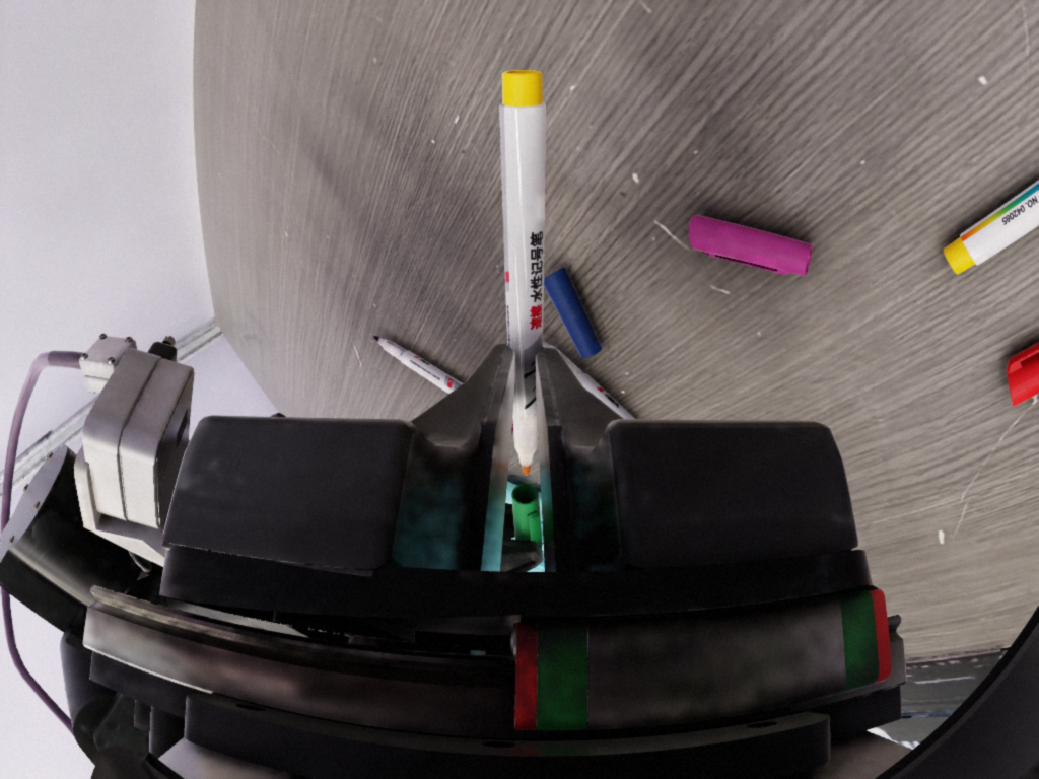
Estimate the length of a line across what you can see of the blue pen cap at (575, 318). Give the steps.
True size: about 4.1 cm
Endpoints: (552, 272), (593, 354)
Size in the image = sqrt((593 - 552)^2 + (354 - 272)^2) = 92 px
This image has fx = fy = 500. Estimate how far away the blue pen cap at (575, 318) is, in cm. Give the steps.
Depth = focal length * true size / size in the image = 500 * 4.1 / 92 = 22.3 cm
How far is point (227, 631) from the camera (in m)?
0.04
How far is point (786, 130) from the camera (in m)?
0.12
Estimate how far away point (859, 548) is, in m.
0.19
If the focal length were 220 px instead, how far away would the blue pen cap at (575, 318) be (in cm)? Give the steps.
Depth = focal length * true size / size in the image = 220 * 4.1 / 92 = 9.8 cm
